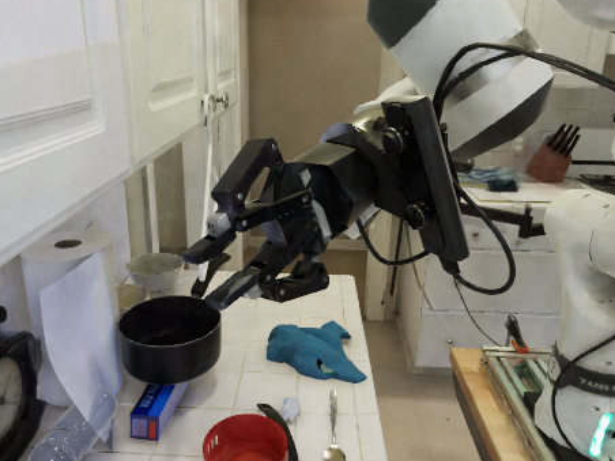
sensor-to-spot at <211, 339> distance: 88 centimeters.
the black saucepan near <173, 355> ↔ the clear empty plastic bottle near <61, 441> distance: 20 centimeters.
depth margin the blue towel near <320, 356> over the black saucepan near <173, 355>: 16 centimeters.
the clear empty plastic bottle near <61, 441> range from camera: 72 centimeters.
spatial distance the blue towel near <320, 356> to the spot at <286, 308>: 27 centimeters.
